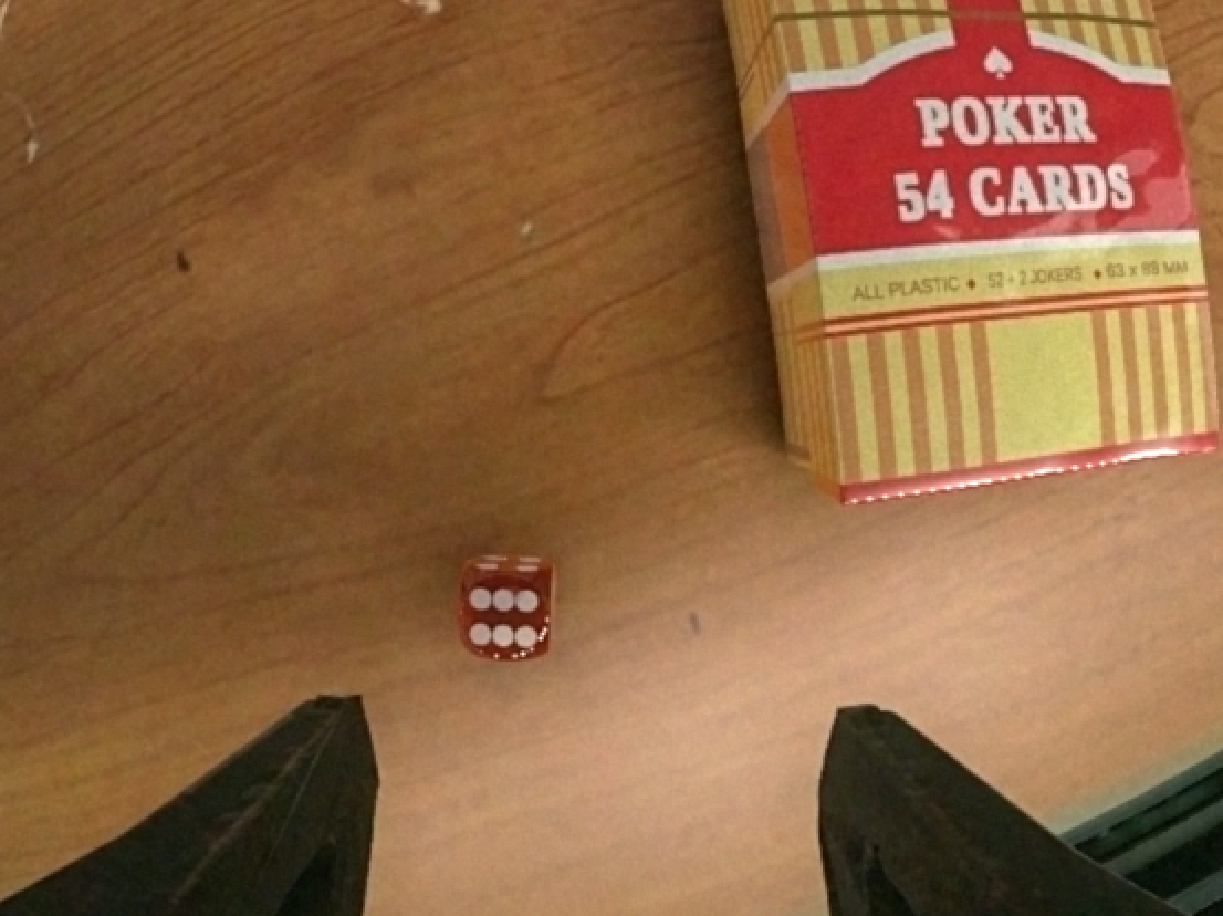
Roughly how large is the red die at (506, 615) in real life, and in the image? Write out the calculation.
Actual span ≈ 1.9 cm
Endpoints: (506, 555), (506, 661)
Span in pixels = 661 - 555 = 106 px
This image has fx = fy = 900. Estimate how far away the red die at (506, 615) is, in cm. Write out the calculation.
Depth = focal length × actual span / span in pixels = 900 × 1.9 / 106 = 16.1 cm
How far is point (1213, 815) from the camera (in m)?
0.182
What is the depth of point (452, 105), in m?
0.158
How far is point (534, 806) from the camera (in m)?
0.170
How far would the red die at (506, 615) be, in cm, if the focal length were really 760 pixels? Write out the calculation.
Depth = focal length × actual span / span in pixels = 760 × 1.9 / 106 = 13.6 cm
